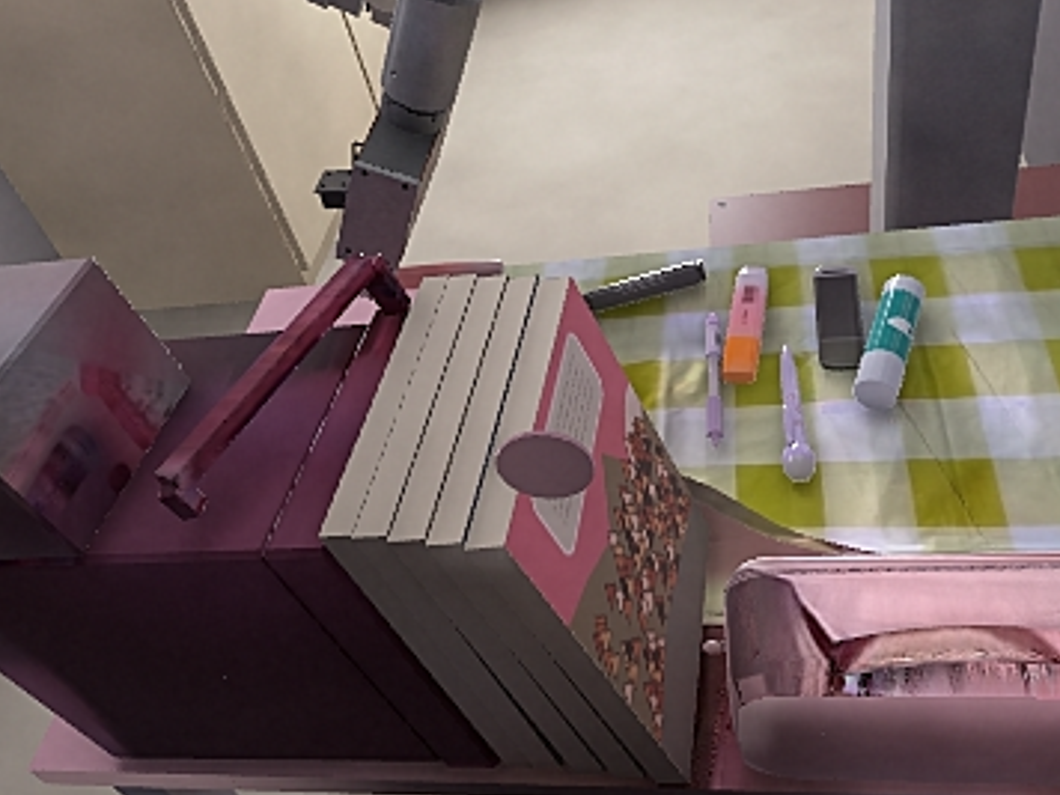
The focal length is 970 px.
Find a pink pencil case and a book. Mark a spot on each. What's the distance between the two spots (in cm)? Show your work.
Pink pencil case: at (1049, 620), depth ≈ 43.8 cm
Book: at (465, 659), depth ≈ 45.3 cm
Offset in the image plane ≈ 26.6 cm
Depth offset = 45.3 − 43.8 = 1.5 cm
Distance = √(offset in the image plane² + depth offset²) = √(26.6² + 1.5²) = 26.6 cm
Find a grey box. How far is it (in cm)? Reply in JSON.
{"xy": [58, 400], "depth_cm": 42.6}
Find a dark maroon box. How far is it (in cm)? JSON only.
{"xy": [257, 510], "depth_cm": 43.2}
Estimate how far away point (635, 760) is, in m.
0.503
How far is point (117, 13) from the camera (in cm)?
169.0
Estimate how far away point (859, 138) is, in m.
2.163
